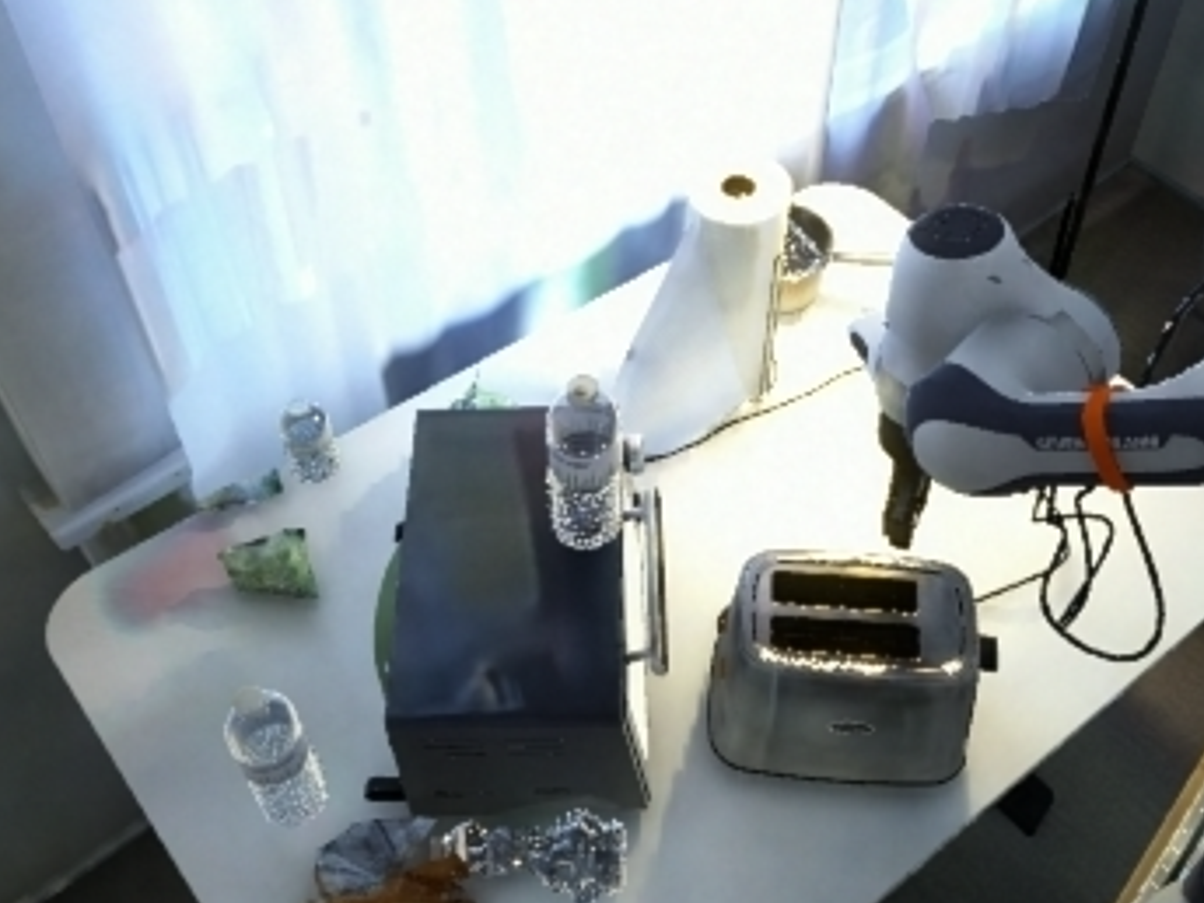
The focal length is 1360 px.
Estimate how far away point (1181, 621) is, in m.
1.475
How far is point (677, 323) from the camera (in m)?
1.522
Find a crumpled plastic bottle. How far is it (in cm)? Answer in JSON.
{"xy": [575, 869], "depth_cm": 121.5}
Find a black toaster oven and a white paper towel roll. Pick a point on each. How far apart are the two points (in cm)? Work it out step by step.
Black toaster oven: pixel (526, 694), depth ≈ 116.1 cm
White paper towel roll: pixel (726, 281), depth ≈ 149.7 cm
Gap across the image ≈ 43.4 cm
Depth gap = 149.7 - 116.1 = 33.6 cm
Straight-line distance = √(gap across the image² + depth gap²) = √(43.4² + 33.6²) = 54.9 cm
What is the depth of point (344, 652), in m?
1.411
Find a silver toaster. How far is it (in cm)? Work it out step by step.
Location: (845, 712)
Edges: (842, 783), (863, 553)
Apparent span = √((863 - 842)² + (783 - 553)²) = 231 px
Real span ≈ 22.5 cm
Distance = focal length · real span / apparent span = 1360 · 22.5 / 231 = 132.5 cm
